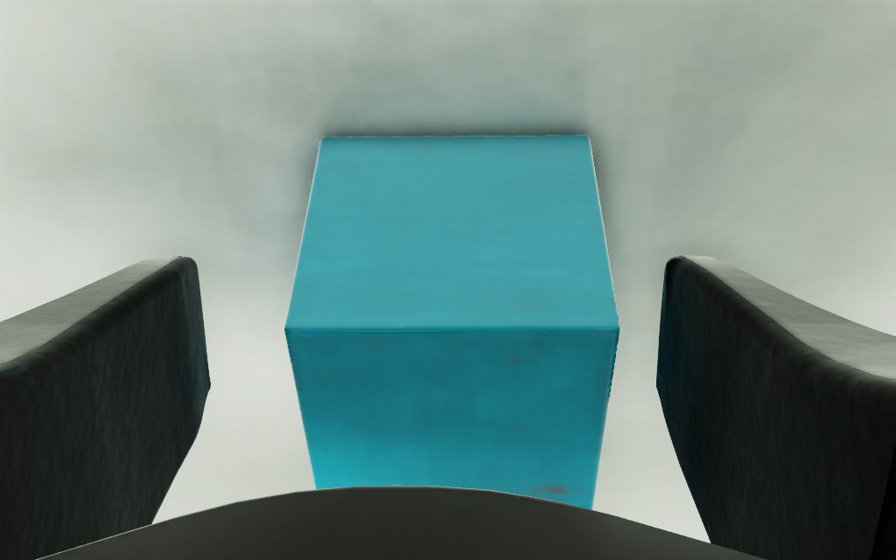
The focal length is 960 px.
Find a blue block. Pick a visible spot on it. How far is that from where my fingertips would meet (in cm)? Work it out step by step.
Where the fingertips would meet: pixel (430, 329), depth: about 13.9 cm
Blue block: pixel (502, 285), depth: about 11.7 cm
Forward = object depth - fingertip depth = 11.7 - 13.9 = -2.2 cm
Right of the fingertips: about 0.9 cm
Down from the fingertips: about -0.6 cm
Distance = sqrt(forward^2 + right^2 + down^2) = sqrt((-2.2)^2 + 0.9^2 + (-0.6)^2) = 2.5 cm
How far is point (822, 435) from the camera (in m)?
0.082
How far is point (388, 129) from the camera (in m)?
0.140
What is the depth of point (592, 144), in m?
0.142
